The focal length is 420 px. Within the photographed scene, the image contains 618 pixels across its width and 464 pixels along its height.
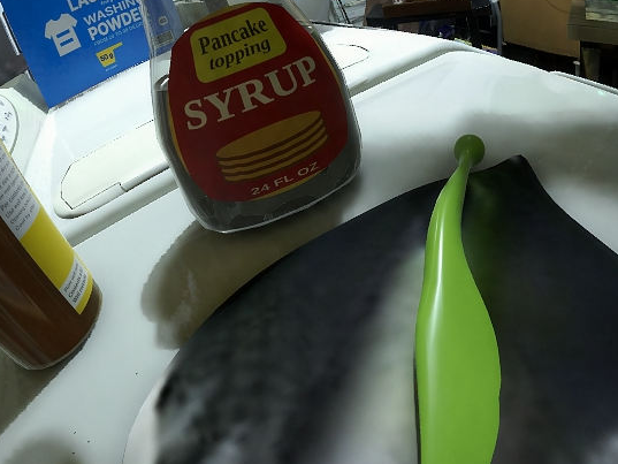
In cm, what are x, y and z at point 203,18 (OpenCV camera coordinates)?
(-4.0, -8.2, 14.4)

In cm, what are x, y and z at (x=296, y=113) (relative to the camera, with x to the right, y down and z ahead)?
(-0.5, -5.1, 17.5)

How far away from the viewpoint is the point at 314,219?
20.8 cm

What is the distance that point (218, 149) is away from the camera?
0.17 metres

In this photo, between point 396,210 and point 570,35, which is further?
point 570,35

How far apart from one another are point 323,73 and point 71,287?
149 millimetres

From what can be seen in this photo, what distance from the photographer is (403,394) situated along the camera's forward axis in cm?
11.4

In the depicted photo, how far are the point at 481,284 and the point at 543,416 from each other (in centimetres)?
5.4

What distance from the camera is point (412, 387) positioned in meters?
0.12

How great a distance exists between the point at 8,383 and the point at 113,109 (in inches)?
15.84

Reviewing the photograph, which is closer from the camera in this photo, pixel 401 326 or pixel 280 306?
pixel 401 326

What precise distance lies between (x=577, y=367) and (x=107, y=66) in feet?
2.48

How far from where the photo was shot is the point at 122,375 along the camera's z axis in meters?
0.16

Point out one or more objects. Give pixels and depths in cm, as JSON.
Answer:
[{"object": "detergent dispenser lid", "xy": [114, 158], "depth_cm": 32.9}, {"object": "clear bottle", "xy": [226, 7], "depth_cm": 14.4}, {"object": "green utensil", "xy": [454, 298], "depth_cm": 12.4}]

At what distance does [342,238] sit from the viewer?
0.580ft

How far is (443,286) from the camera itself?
0.417ft

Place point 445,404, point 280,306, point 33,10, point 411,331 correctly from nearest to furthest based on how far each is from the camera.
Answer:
point 445,404, point 411,331, point 280,306, point 33,10

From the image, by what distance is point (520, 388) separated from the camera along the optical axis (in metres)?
0.10
